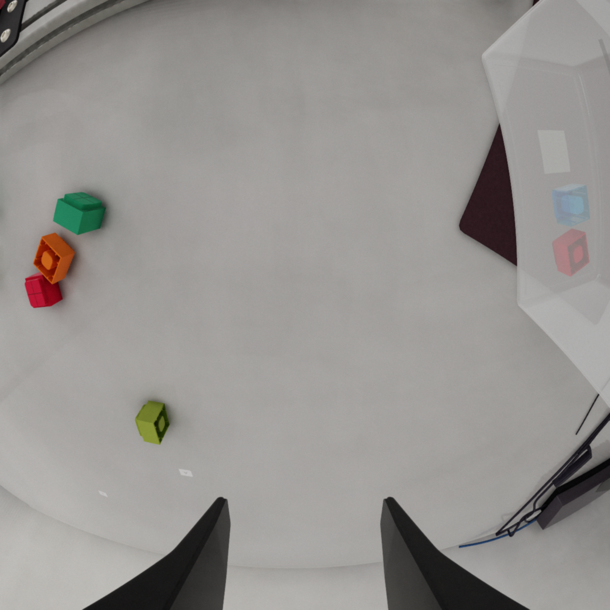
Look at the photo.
Is the target, the orange toy brick at pixel (x=61, y=254), left or right of where the fingers are?

left

Is the target, the green toy brick at pixel (x=71, y=217), left or right of where the fingers are?

left

Is the target, the mouse mat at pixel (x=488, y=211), left or right of where the fingers are?

right

